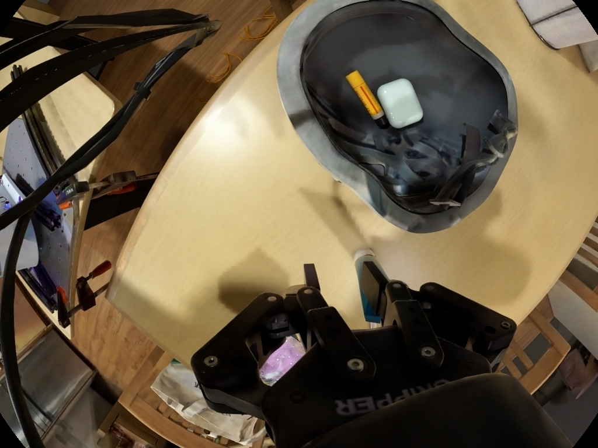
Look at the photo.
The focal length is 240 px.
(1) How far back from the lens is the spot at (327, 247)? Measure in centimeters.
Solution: 33.7 centimeters
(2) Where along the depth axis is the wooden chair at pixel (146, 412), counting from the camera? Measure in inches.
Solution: 17.9 inches
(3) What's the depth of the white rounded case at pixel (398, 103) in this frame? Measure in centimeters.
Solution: 22.7 centimeters
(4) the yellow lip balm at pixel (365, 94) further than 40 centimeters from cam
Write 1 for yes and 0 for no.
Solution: 0
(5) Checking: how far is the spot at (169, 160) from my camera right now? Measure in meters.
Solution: 0.315 meters
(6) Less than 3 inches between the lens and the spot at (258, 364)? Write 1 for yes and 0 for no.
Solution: 0
